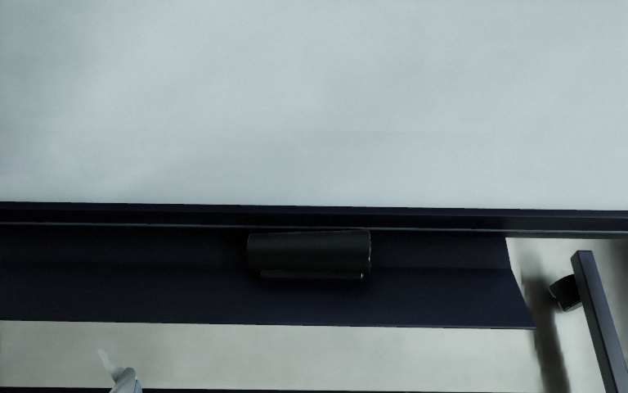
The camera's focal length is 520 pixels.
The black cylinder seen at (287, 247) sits 0.154 m from the camera.
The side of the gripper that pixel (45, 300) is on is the left.
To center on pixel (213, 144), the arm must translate left.
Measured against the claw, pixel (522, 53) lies right.
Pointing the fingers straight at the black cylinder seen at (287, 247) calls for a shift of 0.000 m to the right and 0.004 m up.
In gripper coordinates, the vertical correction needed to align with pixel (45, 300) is 0.010 m down.
